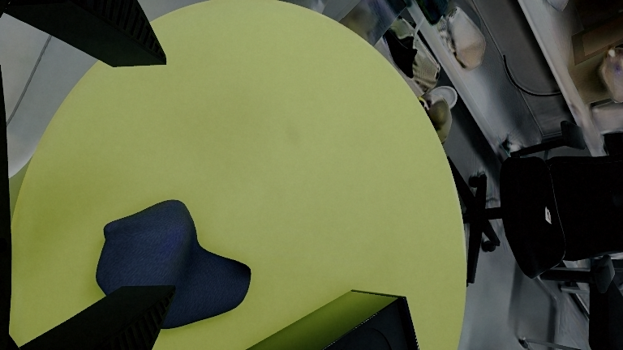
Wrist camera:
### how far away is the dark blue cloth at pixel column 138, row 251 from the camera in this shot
0.253 meters

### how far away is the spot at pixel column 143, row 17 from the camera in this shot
0.153 meters

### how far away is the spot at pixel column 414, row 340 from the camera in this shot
0.377 meters

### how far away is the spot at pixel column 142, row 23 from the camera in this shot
0.154 meters

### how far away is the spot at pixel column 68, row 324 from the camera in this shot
0.134 meters

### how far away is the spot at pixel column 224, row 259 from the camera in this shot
0.329 meters

